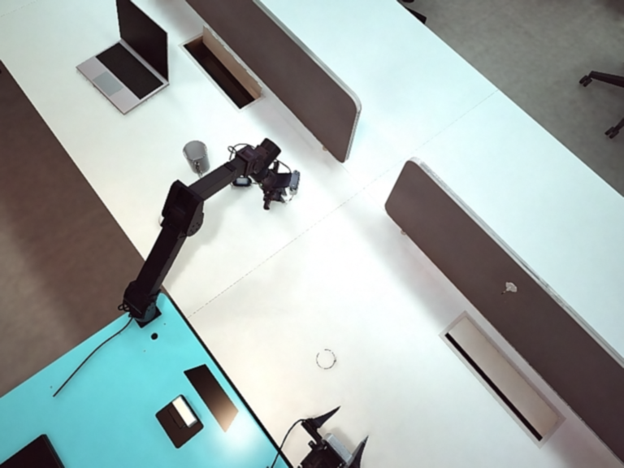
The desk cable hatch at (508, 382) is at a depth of 1.23m.
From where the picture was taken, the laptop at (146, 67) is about 1.55m away.
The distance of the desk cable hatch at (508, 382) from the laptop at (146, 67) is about 1.60m.
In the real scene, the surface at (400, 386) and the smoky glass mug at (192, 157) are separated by 0.97m, point to point.
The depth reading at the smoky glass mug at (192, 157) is 1.41m.
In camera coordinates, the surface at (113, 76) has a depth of 1.53m.
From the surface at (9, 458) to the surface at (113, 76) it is 1.22m.
